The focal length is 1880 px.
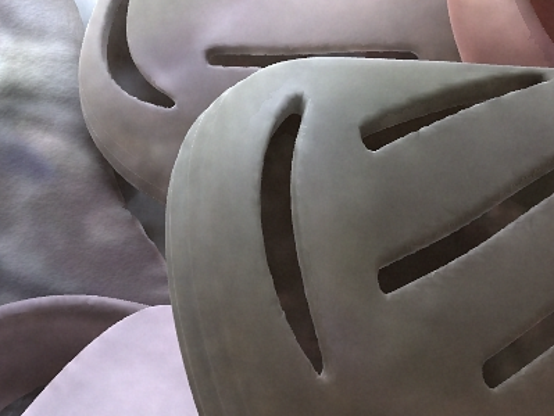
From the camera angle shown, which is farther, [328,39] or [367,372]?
[328,39]

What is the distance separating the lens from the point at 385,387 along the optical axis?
1.126ft

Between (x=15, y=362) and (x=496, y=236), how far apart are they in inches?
7.12

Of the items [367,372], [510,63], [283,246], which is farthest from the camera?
[510,63]

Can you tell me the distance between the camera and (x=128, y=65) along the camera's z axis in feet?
1.82

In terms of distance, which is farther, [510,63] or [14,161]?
[14,161]

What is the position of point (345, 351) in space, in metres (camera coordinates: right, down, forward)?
(0.012, 0.026, 0.342)

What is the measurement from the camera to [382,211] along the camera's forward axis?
0.35m

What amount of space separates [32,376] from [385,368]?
176 millimetres

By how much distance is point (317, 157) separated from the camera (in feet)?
1.14

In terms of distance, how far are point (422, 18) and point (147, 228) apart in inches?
4.34

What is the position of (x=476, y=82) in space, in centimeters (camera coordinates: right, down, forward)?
(4.0, -2.5, 37.5)

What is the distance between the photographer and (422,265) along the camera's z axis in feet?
1.38

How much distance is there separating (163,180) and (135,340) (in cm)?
8.6

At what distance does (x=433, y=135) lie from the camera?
0.36 metres

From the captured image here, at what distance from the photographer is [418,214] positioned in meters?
0.35

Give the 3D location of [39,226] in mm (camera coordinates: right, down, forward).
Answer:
(-67, 5, 527)

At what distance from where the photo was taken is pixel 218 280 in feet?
1.15

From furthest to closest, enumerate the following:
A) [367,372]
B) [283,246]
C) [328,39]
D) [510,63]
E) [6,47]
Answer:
[6,47] → [328,39] → [510,63] → [283,246] → [367,372]

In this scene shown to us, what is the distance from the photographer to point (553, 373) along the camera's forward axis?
0.35 m

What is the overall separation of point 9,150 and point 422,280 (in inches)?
8.74

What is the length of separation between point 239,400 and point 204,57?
18.1cm

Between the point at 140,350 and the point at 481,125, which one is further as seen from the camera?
the point at 140,350
